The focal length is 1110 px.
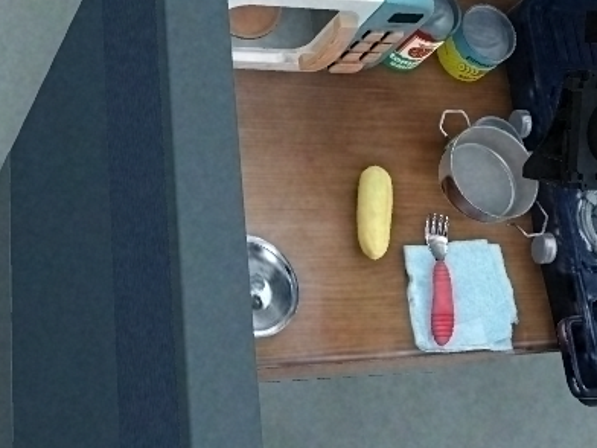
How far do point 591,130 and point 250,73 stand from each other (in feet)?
1.083

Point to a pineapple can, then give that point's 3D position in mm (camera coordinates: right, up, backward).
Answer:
(472, 64), at (178, 163, -1132)

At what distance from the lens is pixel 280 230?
3.378 feet

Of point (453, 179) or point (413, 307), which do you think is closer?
point (453, 179)

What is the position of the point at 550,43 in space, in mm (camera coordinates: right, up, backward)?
(266, 191, -1171)

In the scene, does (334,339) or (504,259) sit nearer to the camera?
(334,339)

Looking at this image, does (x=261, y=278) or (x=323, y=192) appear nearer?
(x=261, y=278)

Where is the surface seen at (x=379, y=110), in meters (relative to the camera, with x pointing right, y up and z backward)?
(0.082, 0.114, -1.112)

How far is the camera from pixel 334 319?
1.025m

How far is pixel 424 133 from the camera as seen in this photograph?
3.693 feet

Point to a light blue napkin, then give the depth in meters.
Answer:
(477, 329), 1.077 meters

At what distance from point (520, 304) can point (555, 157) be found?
19.6cm

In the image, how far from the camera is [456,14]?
3.586 ft

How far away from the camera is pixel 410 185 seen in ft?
3.612

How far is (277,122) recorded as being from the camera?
41.80 inches

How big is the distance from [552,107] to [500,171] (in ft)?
0.472

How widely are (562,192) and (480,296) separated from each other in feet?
0.444

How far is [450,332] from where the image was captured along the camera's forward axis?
1048 mm

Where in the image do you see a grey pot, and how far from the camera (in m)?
(478, 162), 1.037 m

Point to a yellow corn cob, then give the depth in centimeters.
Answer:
(369,224), 103.9 centimeters

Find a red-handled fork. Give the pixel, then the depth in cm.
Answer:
(445, 304), 105.1 cm

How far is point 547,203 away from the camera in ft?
3.671
